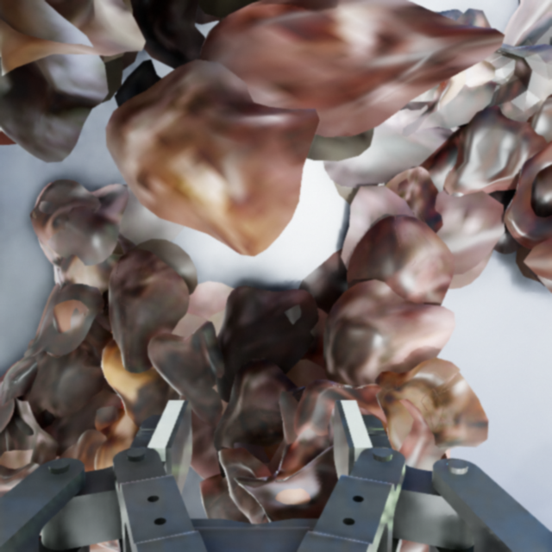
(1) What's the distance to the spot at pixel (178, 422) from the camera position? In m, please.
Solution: 0.19 metres
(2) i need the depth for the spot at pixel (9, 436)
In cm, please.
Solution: 34 centimetres
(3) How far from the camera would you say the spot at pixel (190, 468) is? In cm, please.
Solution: 36 centimetres
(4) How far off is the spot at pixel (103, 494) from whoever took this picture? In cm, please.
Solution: 16 centimetres
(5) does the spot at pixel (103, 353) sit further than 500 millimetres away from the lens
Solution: No
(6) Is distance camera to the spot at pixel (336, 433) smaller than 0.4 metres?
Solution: Yes
